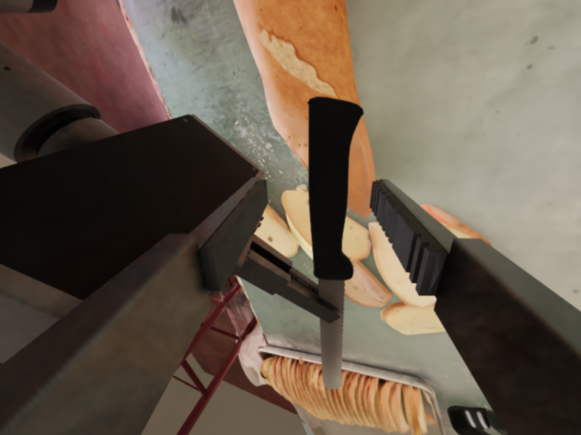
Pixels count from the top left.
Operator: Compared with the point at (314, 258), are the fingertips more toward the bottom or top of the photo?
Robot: Top
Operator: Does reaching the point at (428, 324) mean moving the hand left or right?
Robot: Right
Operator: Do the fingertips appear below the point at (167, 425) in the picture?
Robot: No
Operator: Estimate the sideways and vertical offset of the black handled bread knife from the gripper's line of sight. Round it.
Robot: Right: 0.01 m, down: 0.03 m
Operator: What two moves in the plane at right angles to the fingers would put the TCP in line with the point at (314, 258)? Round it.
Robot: Left: 0.00 m, down: 0.06 m
